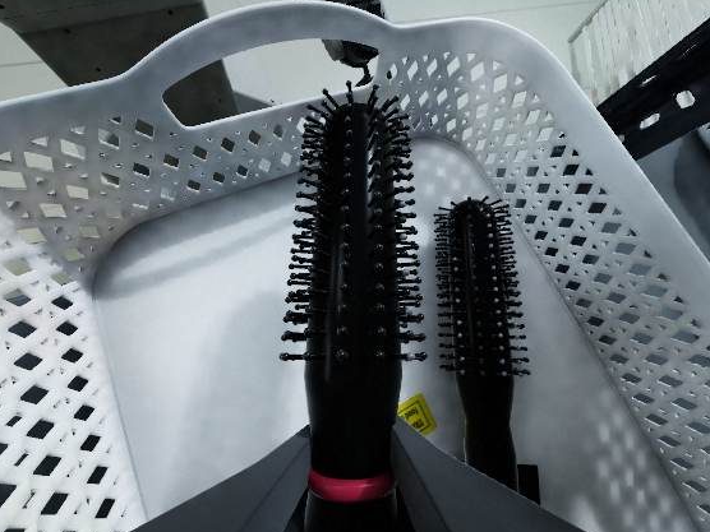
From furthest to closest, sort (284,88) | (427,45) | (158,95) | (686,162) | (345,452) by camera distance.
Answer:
(284,88)
(686,162)
(427,45)
(158,95)
(345,452)

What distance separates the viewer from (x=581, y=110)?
0.131m

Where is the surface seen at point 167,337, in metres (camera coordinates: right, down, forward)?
(-0.090, 0.034, 0.141)

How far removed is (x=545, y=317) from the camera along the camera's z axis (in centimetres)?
17.3

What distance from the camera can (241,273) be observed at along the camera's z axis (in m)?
0.152

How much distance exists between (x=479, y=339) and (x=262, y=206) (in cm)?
13.4

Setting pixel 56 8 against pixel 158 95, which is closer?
pixel 158 95

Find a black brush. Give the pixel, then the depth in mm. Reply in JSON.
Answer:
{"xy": [363, 143], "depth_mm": 89}

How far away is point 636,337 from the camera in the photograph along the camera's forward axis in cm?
18.3

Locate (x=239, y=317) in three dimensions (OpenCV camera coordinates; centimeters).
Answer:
(-5.9, 2.5, 14.7)

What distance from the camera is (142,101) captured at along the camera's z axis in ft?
0.338

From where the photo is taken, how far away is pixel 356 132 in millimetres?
90

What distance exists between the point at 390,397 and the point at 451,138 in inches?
7.05

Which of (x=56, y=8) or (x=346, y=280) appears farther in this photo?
(x=56, y=8)

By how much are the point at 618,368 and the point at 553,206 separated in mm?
109

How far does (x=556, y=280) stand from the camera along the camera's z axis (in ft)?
0.573

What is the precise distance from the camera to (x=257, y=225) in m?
0.160
